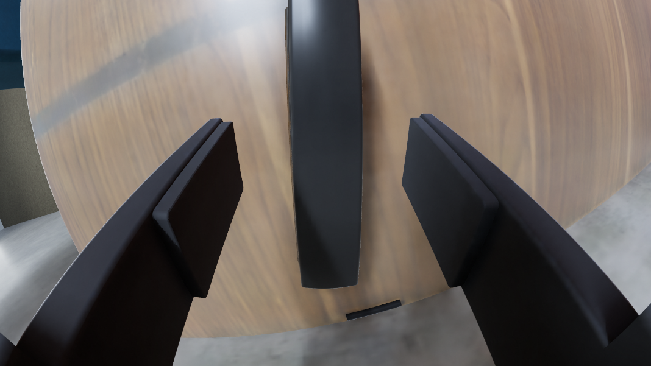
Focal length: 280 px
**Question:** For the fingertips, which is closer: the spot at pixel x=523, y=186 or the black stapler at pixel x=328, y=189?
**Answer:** The hand is nearer to either the spot at pixel x=523, y=186 or the black stapler, and that one is the black stapler.

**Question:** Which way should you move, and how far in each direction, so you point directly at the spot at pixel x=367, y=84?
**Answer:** The lateral and vertical move bringing the gripper in line with the spot at pixel x=367, y=84 is 2.7 cm to the right and 0.2 cm up.

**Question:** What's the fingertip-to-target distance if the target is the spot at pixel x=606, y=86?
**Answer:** Right now, the spot at pixel x=606, y=86 is 27.3 cm from the gripper tips.

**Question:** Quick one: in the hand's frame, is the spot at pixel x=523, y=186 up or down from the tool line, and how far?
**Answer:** The TCP, moving up or down in the tool frame to center on the spot at pixel x=523, y=186, needs to go 6.4 cm down.

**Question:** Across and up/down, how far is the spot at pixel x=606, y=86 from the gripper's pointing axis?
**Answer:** The sideways and vertical offset from the gripper's axis to the spot at pixel x=606, y=86 is 26.0 cm to the right and 1.8 cm up.

